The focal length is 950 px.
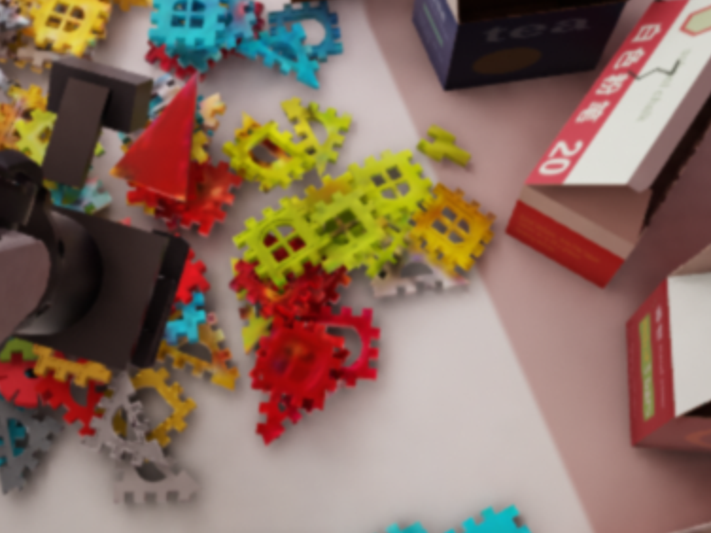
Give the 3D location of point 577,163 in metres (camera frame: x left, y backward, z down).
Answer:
(-0.131, -0.564, -0.061)

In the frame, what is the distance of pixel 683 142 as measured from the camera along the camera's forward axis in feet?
2.223

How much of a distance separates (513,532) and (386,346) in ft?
0.452

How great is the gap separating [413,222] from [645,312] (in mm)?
163

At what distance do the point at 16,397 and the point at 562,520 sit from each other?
13.36 inches

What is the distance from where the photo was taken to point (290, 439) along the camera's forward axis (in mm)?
592

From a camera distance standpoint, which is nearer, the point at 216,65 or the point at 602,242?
the point at 602,242

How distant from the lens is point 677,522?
0.579m

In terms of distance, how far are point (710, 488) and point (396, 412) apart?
197mm

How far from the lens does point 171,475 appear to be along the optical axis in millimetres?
569

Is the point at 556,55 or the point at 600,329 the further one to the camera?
the point at 556,55

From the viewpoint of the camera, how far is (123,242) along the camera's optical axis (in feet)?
1.452

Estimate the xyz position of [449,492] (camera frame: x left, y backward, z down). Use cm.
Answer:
(-5.7, -58.2, 13.8)

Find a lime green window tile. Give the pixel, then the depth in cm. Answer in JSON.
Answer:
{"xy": [299, 214], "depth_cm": 61.6}

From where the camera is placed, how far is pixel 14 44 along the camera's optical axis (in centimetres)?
67.6

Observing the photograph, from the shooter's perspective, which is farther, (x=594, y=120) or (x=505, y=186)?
(x=505, y=186)

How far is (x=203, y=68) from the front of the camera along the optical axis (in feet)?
2.201

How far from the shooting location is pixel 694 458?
1.950 feet
